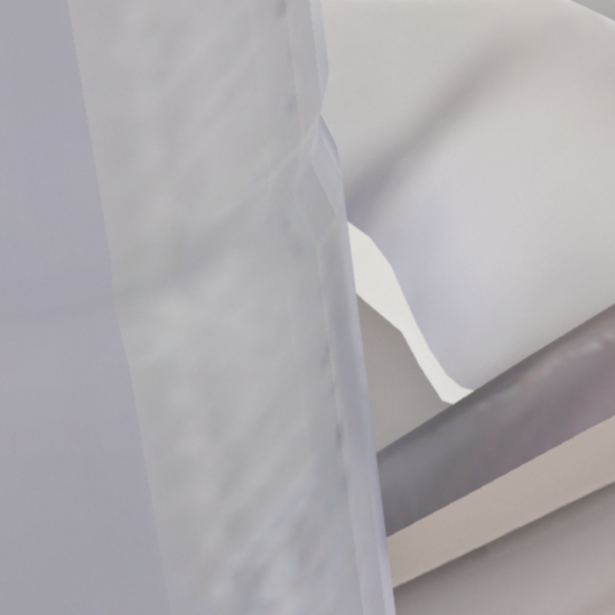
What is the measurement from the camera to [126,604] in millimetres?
342

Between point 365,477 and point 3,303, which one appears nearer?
point 3,303

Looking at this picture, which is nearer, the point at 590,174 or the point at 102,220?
the point at 102,220

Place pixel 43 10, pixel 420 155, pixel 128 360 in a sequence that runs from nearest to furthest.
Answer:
pixel 43 10 → pixel 128 360 → pixel 420 155

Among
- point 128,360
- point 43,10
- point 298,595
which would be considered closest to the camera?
point 43,10

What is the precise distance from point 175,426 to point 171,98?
3.5cm

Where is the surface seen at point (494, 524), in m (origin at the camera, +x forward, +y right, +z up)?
(0.406, 0.022, -0.025)

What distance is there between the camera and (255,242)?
13.11 inches

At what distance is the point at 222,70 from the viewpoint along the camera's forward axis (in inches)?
12.53

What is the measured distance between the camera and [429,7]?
18.15 inches

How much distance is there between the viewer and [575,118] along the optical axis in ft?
1.486

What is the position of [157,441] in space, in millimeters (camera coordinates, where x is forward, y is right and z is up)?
(333, -14, -13)

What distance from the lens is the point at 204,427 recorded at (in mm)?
335

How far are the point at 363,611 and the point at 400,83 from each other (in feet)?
0.331

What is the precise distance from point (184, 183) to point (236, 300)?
0.053ft

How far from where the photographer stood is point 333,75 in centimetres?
43.8

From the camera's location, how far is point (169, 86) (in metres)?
0.315

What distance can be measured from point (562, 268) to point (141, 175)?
0.128 m

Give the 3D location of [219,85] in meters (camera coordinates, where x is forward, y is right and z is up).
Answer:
(0.319, -0.008, 0.020)

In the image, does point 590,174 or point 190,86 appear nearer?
point 190,86

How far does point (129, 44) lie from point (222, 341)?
0.035 metres

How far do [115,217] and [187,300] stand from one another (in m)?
0.014

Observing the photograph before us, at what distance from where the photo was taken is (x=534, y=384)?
0.408m
